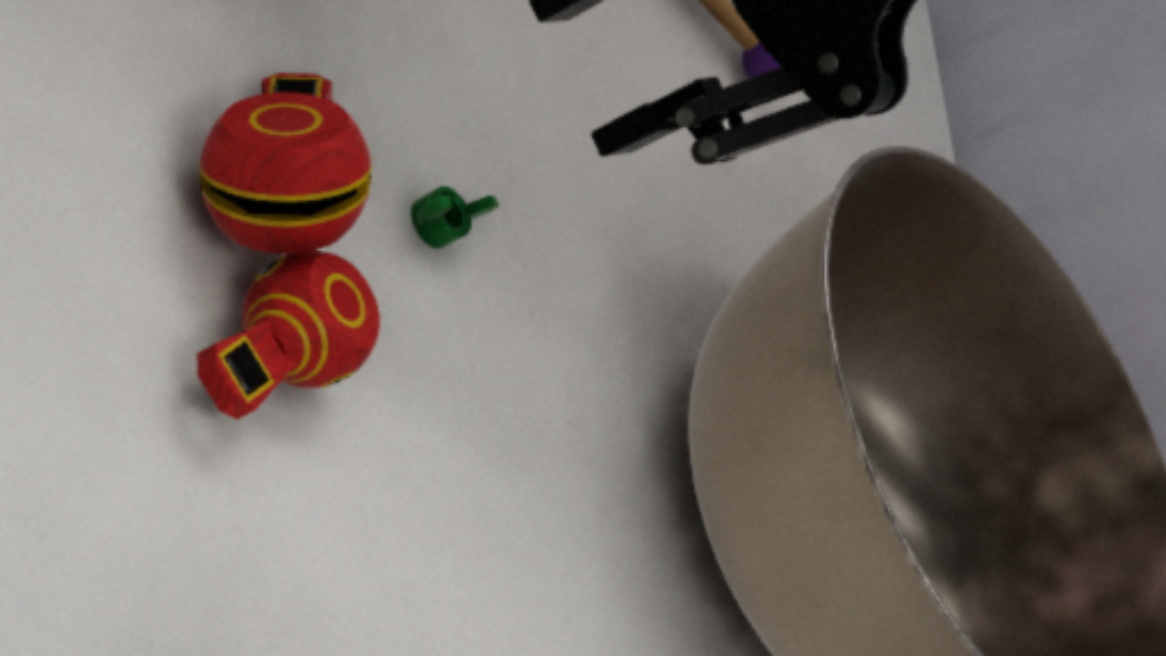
- Which is at a greater distance from the camera, the metal bowl or the block at pixel 281,190?
- the metal bowl
- Does the width of the block at pixel 281,190 exceed 9 cm?
- no
- Give the depth of the wing nut relative to the camera.
- ~98.6 cm
